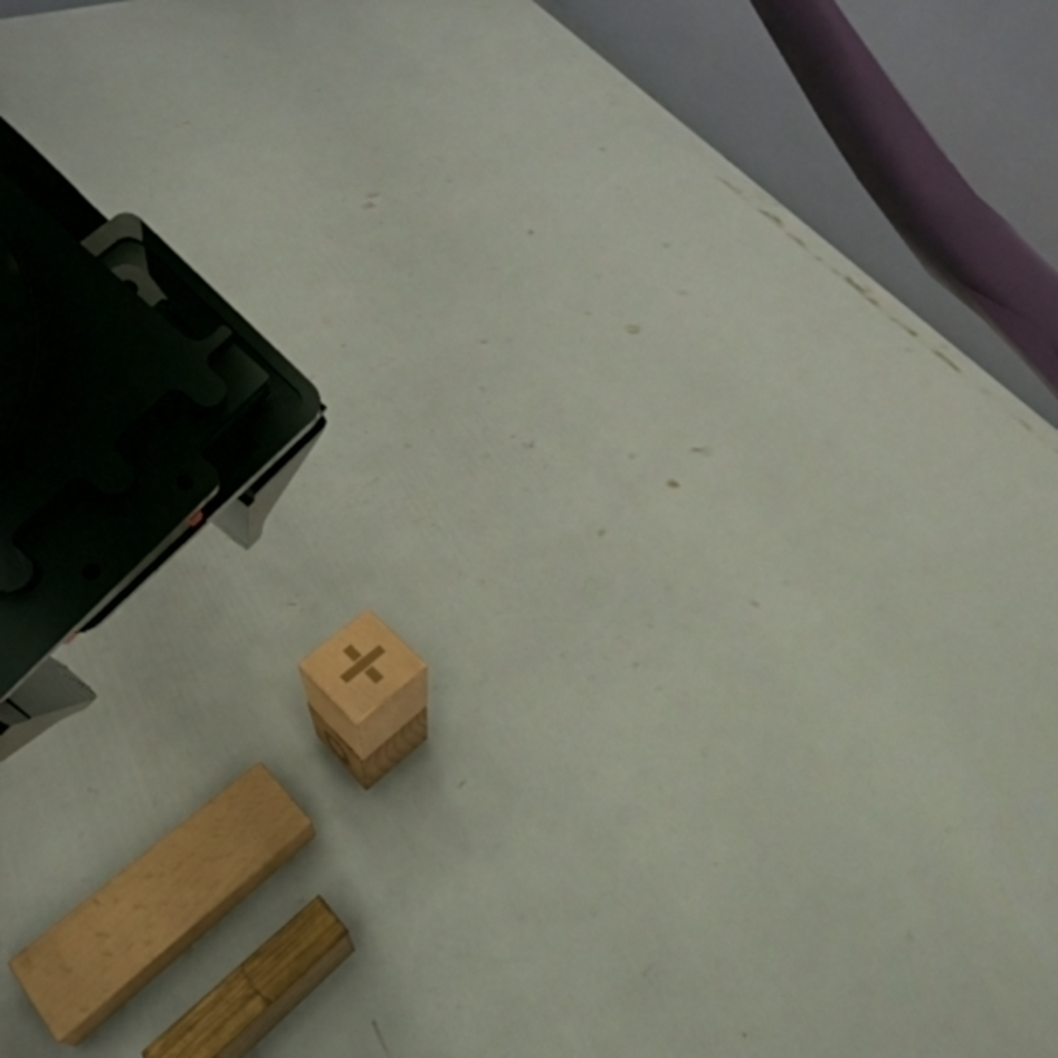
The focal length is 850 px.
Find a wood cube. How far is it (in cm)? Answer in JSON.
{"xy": [384, 668], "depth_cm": 27.4}
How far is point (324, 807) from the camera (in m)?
0.306
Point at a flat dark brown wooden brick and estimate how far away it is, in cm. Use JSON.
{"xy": [313, 961], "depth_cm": 25.0}
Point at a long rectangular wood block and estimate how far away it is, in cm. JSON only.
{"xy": [106, 974], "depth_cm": 25.5}
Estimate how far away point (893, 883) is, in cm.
30.8
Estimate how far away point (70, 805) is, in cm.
29.8
